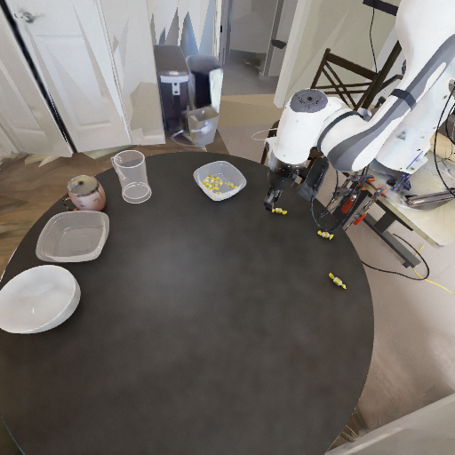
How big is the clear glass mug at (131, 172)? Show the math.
True span: about 17.5 cm
Edges: (125, 151), (141, 202)
Span in pixels = sqrt((141 - 125)^2 + (202 - 151)^2) = 53 px
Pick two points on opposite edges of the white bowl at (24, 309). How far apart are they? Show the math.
True span: about 16.0 cm
Edges: (40, 265), (40, 332)
Span in pixels = 332 - 265 = 67 px
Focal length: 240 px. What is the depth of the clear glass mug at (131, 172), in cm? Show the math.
Distance = focal length * true span / span in pixels = 240 * 17.5 / 53 = 79.2 cm
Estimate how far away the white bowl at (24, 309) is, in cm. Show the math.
Distance = focal length * true span / span in pixels = 240 * 16.0 / 67 = 57.3 cm
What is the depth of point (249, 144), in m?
2.404
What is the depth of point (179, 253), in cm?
72.8
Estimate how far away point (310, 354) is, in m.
0.595
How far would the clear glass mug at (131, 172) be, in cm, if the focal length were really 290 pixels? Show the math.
Distance = focal length * true span / span in pixels = 290 * 17.5 / 53 = 95.8 cm
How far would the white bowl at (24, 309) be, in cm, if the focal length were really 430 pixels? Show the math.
Distance = focal length * true span / span in pixels = 430 * 16.0 / 67 = 102.7 cm
